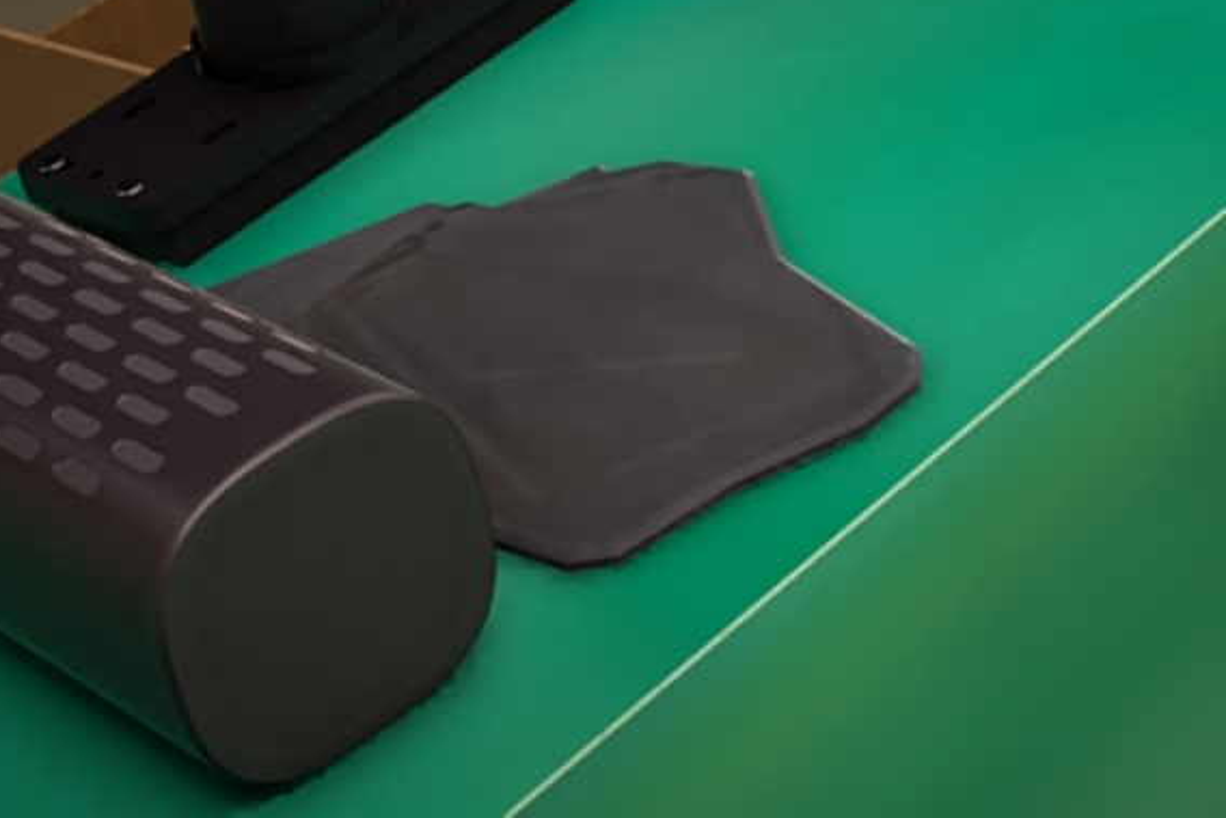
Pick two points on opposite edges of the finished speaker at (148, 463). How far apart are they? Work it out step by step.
Actual size ≈ 10.1 cm
Opposite edges: (51, 664), (227, 302)
Size in the image = √((227 − 51)² + (664 − 302)²) = 403 px
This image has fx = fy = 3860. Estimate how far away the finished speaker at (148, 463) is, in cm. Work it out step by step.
Distance from the camera = focal length × actual size / size in the image = 3860 × 10.1 / 403 = 96.7 cm
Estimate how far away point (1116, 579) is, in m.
0.94
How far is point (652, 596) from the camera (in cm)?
98.4
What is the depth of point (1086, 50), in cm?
117.7
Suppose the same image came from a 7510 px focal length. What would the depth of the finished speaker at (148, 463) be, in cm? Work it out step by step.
Distance from the camera = focal length × actual size / size in the image = 7510 × 10.1 / 403 = 188.2 cm
